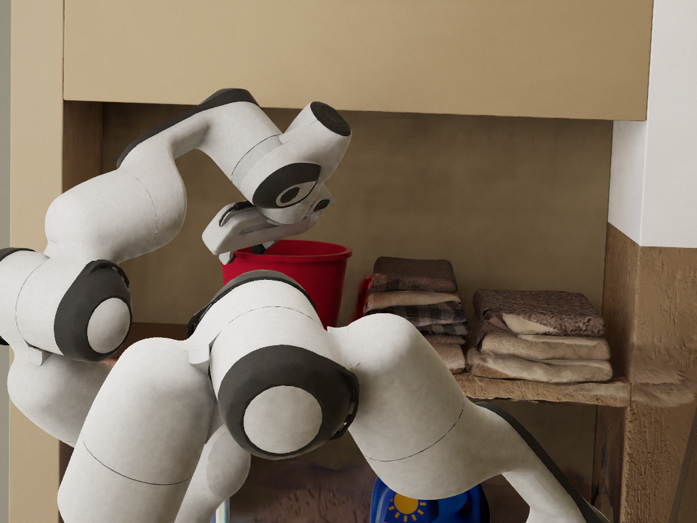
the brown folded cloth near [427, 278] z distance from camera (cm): 234
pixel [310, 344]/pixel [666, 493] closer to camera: pixel [310, 344]
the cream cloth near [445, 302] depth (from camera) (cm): 233
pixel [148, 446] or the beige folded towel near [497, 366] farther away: beige folded towel near [497, 366]
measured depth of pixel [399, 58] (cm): 227
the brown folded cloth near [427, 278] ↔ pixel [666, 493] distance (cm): 48
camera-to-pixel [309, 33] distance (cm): 227
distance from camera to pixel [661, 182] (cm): 228
